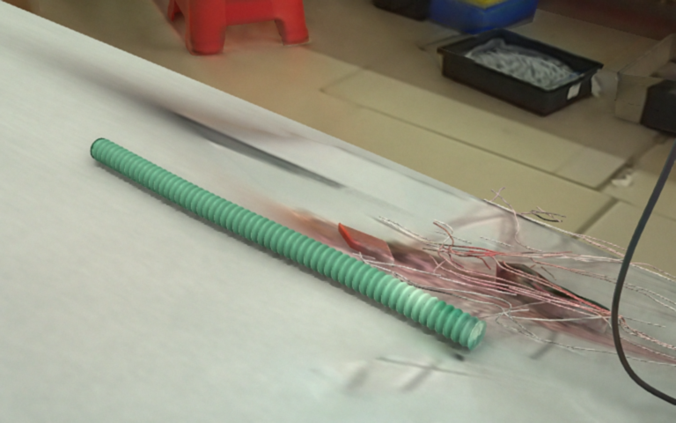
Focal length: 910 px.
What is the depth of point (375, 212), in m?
0.811
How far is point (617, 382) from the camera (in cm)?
62.9
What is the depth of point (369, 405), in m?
0.604
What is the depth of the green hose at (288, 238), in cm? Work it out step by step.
True size ≈ 2.3 cm
Edges: (280, 254), (293, 229)
Size in pixels = √((293 − 280)² + (254 − 229)²) = 28 px
Distance from the camera = focal length × true size ÷ size in pixels = 910 × 2.3 ÷ 28 = 74.8 cm
